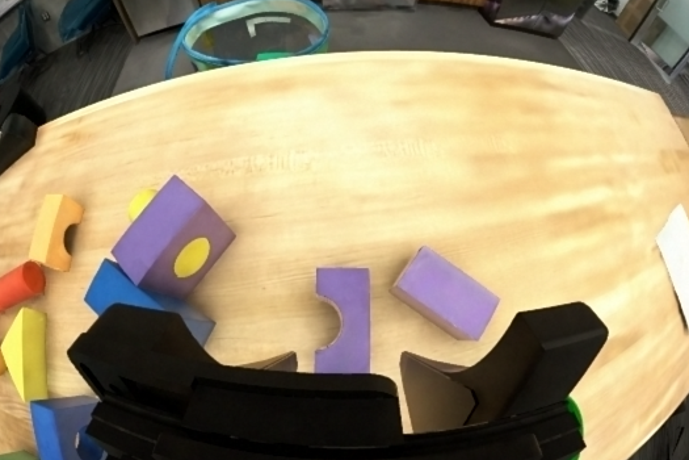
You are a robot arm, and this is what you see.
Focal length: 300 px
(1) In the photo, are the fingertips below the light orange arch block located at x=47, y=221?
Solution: yes
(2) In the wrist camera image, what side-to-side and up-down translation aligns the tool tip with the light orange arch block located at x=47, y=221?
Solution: left: 31 centimeters; up: 4 centimeters
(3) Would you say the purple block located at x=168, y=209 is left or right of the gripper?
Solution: left
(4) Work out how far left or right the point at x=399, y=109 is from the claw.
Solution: right: 6 centimeters
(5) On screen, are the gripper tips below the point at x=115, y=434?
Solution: no
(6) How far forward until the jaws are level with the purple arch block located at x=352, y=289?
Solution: 6 centimeters
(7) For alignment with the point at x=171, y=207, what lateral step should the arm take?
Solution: left: 12 centimeters
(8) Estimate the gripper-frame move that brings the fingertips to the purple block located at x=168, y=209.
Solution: left: 12 centimeters; up: 6 centimeters; forward: 6 centimeters
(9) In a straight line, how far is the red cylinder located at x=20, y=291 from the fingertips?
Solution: 36 centimeters
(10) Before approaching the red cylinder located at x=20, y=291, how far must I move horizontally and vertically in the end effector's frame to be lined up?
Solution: left: 35 centimeters; down: 2 centimeters
